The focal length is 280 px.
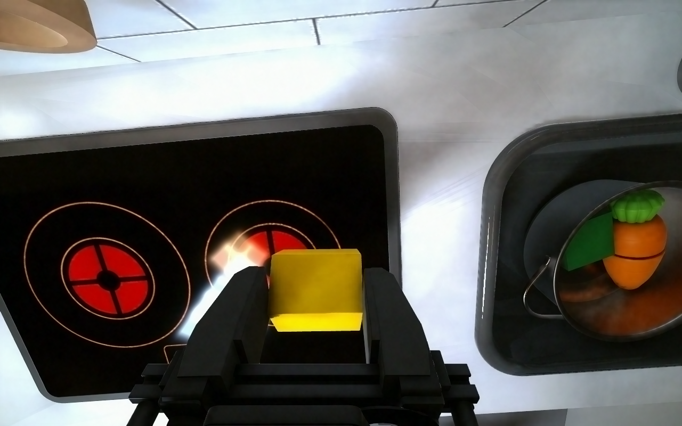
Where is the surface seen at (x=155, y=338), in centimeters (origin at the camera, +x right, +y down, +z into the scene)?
(-13.2, 9.0, 20.0)

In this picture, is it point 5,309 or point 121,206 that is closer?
point 121,206

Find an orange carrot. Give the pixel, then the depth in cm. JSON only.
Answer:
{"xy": [632, 268], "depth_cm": 21.6}

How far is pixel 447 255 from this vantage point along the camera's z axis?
187 millimetres

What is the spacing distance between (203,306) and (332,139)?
0.143m

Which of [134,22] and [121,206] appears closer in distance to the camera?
[134,22]

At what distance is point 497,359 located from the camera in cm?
20.2

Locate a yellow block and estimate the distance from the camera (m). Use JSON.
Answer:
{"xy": [310, 293], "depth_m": 0.118}

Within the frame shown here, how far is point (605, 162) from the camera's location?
0.226 meters

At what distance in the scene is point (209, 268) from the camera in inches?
7.29

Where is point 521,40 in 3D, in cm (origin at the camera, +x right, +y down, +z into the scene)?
(9.8, -9.4, 15.2)

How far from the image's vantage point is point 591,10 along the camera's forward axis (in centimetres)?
13.6

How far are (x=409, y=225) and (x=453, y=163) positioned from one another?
0.046 m

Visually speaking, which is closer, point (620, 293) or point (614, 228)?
point (614, 228)

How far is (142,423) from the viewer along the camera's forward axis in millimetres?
75

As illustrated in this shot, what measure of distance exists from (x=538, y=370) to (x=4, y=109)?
384 mm

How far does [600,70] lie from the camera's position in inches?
6.14

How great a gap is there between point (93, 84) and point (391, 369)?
0.682 feet

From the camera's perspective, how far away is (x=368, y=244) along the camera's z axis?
0.592 feet
